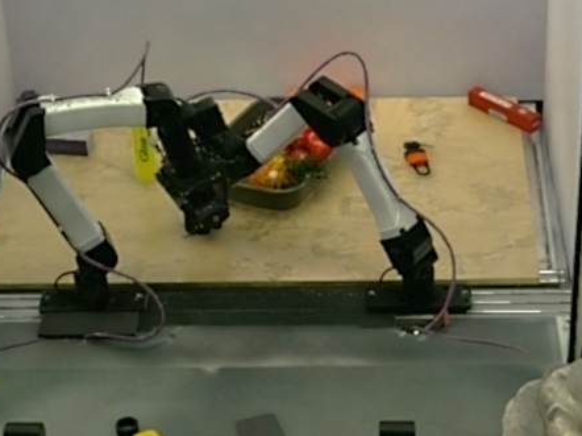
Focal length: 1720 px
From the camera, the spot at pixel <325, 160> is more distant than the dark rectangular slab at pixel <267, 431> by sixty-three centimetres.
From the camera, the spot at pixel <547, 133> is more distant than the spot at pixel <457, 397> by eighty-one centimetres.
From the camera, the spot at pixel <557, 36> is more distant than the spot at pixel <319, 380> by fifty centimetres.
The spot at pixel <236, 283> has a depth from the camera of three hundred thirty-two centimetres.
